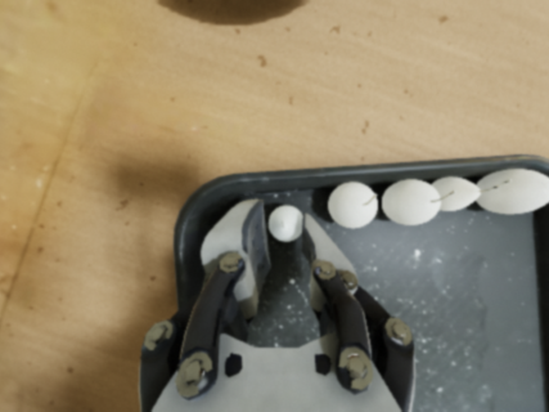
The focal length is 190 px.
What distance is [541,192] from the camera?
9.3 cm

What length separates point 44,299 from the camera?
0.587 feet

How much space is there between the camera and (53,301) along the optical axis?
0.18 metres

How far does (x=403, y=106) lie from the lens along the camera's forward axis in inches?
5.60

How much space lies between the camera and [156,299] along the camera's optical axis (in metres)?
0.17

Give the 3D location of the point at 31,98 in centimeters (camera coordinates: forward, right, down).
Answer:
(18.0, -18.9, -8.6)

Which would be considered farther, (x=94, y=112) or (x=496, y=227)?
(x=94, y=112)

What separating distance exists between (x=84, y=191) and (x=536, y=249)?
365 millimetres

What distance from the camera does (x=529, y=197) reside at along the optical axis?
97mm

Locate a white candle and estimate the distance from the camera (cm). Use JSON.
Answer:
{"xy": [359, 211], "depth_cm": 10.7}

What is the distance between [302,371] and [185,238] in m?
0.11

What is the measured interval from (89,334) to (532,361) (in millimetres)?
356

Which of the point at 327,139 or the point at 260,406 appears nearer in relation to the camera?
the point at 260,406

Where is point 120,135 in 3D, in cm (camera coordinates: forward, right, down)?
(17.1, -11.9, -5.6)

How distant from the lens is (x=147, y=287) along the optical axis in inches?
6.64

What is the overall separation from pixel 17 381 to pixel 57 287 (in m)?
0.08

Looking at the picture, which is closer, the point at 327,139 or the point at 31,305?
the point at 327,139

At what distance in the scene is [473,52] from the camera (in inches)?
5.31
